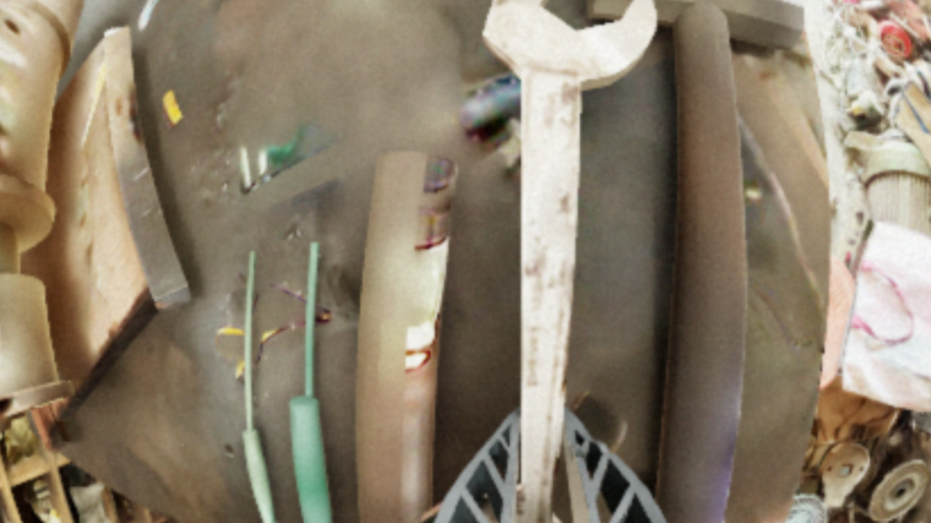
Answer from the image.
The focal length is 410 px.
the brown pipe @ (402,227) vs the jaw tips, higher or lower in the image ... Higher.
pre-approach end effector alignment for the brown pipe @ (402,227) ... 4.9 centimeters left / 4.4 centimeters up.
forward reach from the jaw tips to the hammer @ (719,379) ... 1.6 centimeters.
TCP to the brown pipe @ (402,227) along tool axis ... 4.5 centimeters.
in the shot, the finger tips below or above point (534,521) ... Above.
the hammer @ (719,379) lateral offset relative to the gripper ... 6.9 centimeters right.
